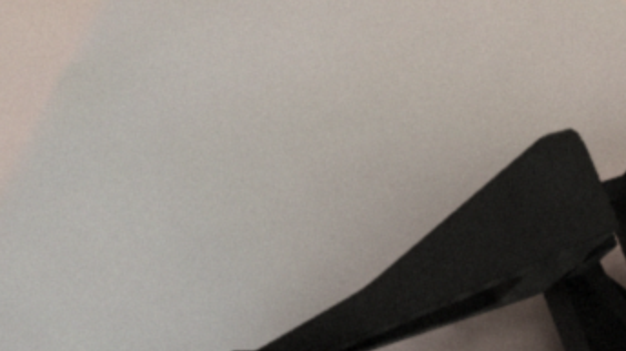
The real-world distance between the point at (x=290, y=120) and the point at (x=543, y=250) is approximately 11.3 cm.
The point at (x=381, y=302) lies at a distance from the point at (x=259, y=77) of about 11.2 cm.
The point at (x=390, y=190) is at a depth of 22.9 cm.
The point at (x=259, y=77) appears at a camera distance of 24.0 cm.
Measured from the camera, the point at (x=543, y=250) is 13.5 cm away.
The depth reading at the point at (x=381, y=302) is 14.5 cm.
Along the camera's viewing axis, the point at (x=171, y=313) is 21.6 cm out.
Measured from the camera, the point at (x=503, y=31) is 24.6 cm away.
